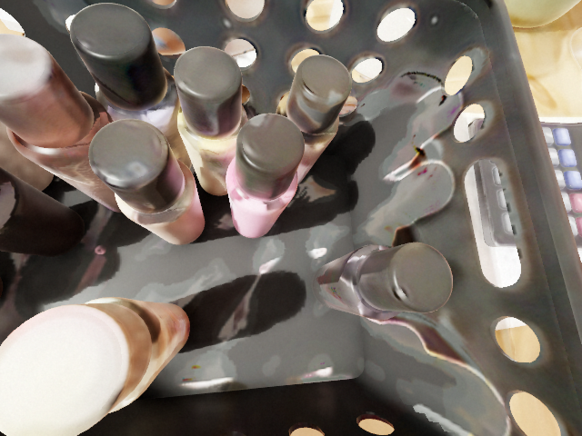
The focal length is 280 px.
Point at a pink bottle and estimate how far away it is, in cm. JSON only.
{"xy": [262, 219], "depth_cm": 12.2}
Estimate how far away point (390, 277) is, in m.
0.090
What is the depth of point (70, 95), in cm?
8.6
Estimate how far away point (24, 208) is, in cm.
10.6
